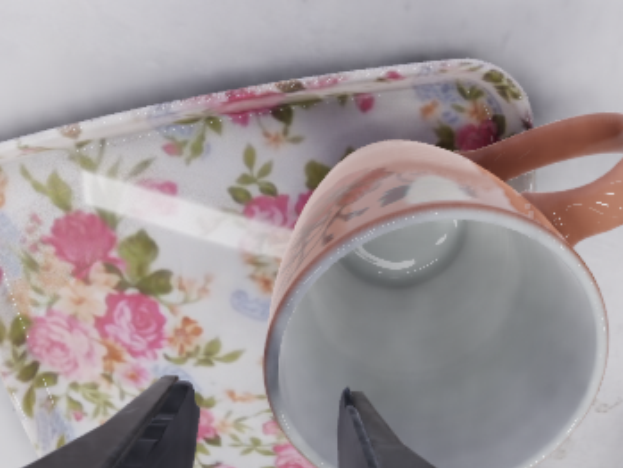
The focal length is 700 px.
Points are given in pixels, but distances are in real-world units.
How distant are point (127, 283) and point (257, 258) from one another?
0.05 metres

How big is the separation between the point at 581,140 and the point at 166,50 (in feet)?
0.45

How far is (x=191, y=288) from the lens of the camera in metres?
0.26

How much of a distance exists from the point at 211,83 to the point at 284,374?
113mm

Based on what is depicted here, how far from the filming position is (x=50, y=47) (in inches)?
8.98

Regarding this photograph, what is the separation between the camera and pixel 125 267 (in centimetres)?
25.8

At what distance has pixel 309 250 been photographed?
15.2 centimetres

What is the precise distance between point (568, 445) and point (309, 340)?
171mm

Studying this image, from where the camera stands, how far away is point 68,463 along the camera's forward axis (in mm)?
93

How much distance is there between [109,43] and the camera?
229 millimetres

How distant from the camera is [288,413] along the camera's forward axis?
16.1cm

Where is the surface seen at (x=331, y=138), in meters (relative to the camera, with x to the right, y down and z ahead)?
(0.007, -0.033, 0.240)

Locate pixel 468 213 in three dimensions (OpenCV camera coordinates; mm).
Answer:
(32, -5, 140)

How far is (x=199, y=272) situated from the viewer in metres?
0.26
